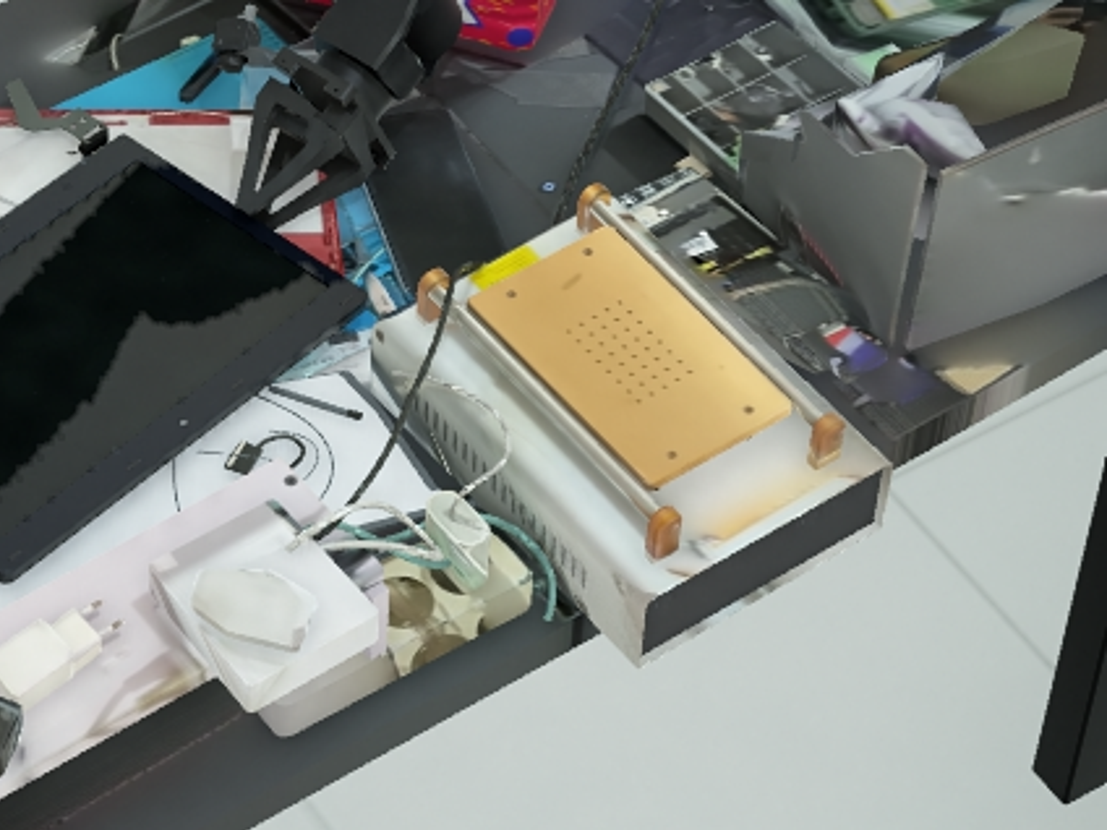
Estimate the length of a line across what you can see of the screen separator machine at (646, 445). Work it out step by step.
Real span ≈ 28.3 cm
Edge pixels: (477, 269), (782, 586)
Span in pixels = √((782 - 477)² + (586 - 269)²) = 440 px
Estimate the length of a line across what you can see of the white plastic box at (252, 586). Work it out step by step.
Real span ≈ 11.1 cm
Edge pixels: (208, 532), (322, 673)
Span in pixels = √((322 - 208)² + (673 - 532)²) = 181 px
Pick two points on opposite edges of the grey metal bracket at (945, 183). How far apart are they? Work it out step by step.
Real span ≈ 17.9 cm
Edge pixels: (893, 74), (1009, 315)
Span in pixels = √((1009 - 893)² + (315 - 74)²) = 267 px
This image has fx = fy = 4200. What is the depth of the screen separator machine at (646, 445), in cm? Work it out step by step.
Distance = focal length × real span / span in pixels = 4200 × 28.3 / 440 = 270.1 cm
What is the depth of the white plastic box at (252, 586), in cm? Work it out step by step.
Distance = focal length × real span / span in pixels = 4200 × 11.1 / 181 = 257.6 cm
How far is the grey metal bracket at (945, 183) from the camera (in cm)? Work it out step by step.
Distance = focal length × real span / span in pixels = 4200 × 17.9 / 267 = 281.6 cm
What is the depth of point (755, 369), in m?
2.576
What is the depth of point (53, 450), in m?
2.627
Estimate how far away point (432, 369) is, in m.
2.620
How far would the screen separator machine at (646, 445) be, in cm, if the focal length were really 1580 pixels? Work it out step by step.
Distance = focal length × real span / span in pixels = 1580 × 28.3 / 440 = 101.6 cm
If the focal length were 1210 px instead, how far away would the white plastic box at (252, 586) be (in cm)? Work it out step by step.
Distance = focal length × real span / span in pixels = 1210 × 11.1 / 181 = 74.2 cm
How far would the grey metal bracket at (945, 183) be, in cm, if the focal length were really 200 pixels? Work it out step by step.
Distance = focal length × real span / span in pixels = 200 × 17.9 / 267 = 13.4 cm
